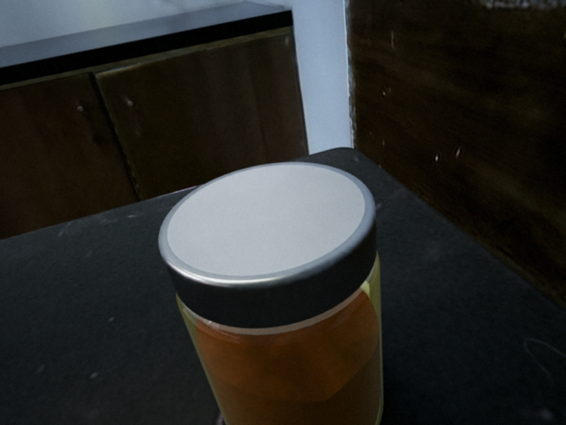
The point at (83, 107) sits 1.090 m from the camera.
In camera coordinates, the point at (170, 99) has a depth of 1.138 m.
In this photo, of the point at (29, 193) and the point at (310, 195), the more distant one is the point at (29, 193).
